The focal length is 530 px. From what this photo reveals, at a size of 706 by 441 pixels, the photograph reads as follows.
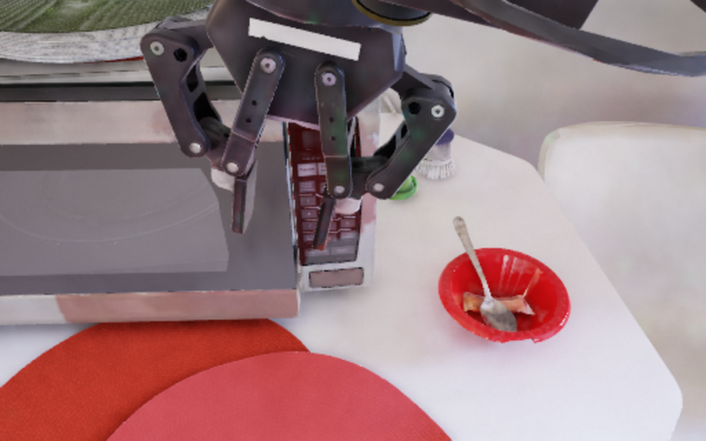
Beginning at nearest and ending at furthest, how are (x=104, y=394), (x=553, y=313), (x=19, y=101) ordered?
(x=19, y=101) < (x=104, y=394) < (x=553, y=313)

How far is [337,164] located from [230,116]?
0.232m

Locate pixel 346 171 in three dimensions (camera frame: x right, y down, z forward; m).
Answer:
(-0.003, -0.023, 0.245)

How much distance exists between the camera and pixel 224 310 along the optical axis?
60.2cm

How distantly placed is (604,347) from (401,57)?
0.521 meters

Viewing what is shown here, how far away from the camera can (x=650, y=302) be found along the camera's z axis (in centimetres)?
99.1

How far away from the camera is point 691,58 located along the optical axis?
0.091 metres

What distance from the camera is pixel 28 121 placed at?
1.449ft

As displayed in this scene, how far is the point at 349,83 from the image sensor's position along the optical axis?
22.0 centimetres

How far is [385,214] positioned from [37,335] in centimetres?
48.0

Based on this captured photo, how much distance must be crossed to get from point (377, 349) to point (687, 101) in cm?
91.7

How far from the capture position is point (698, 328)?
3.134 feet

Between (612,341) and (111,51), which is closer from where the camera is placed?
(111,51)

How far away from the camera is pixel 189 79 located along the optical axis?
24.6cm

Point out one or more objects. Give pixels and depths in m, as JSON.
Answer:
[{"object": "round place mat", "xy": [39, 46], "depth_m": 0.494}, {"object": "metal spoon", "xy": [505, 320], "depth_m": 0.617}, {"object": "red bowl", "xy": [501, 276], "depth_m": 0.665}]

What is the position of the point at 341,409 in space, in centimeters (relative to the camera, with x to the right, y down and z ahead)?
(-1.2, 19.3, 53.5)

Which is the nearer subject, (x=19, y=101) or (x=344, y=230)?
(x=19, y=101)

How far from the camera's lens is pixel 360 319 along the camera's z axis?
0.639 metres
